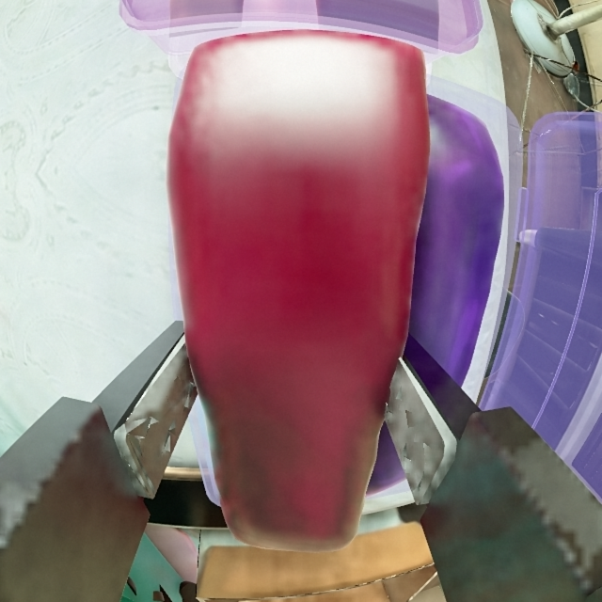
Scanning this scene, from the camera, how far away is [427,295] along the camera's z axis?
0.078m

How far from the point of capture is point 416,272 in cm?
7.6

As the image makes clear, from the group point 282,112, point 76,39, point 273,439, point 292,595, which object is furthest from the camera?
point 292,595

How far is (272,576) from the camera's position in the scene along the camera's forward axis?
0.179 meters

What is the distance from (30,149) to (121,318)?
0.363ft

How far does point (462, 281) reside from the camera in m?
0.079

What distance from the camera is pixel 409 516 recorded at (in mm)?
231

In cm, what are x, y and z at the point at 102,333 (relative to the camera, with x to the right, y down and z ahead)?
(-10.8, 1.8, 14.1)

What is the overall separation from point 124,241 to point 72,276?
0.127 ft

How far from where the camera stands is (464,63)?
0.117m

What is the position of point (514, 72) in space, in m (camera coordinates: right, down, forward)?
(0.765, -0.816, 0.676)

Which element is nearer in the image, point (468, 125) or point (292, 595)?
point (468, 125)

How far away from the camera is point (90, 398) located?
0.498 feet

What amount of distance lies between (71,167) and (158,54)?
0.070 metres

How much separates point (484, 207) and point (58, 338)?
0.211m

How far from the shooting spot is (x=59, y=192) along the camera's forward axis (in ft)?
0.375

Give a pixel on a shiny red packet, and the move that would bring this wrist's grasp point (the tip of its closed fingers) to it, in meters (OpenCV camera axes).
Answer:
(323,307), offset (0.007, -0.012, -0.023)

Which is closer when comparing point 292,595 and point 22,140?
point 22,140
